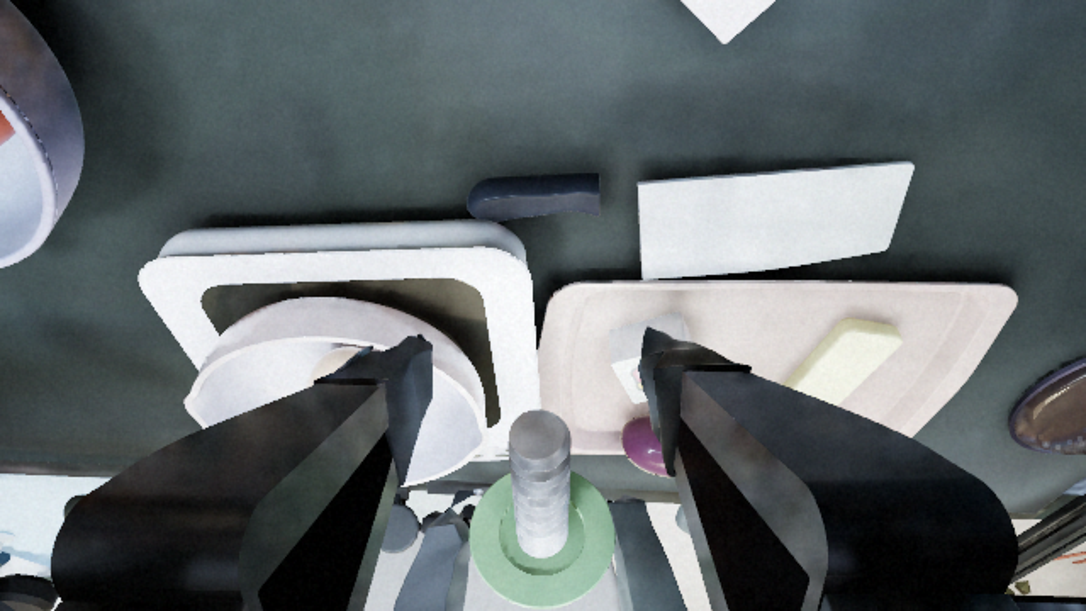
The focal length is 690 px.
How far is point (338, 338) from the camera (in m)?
0.240
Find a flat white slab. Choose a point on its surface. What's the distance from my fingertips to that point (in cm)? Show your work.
Where the fingertips would meet: at (535, 342), depth ≈ 14.8 cm
Flat white slab: at (732, 224), depth ≈ 28.4 cm
Forward = object depth − fingertip depth = 28.4 − 14.8 = 13.6 cm
Right of the fingertips ≈ 8.0 cm
Down from the fingertips ≈ -4.1 cm
Total distance = √(forward² + right² + down²) = √(13.6² + 8.0² + (-4.1)²) = 16.3 cm
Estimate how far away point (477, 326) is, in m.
0.287
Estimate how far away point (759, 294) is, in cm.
32.2
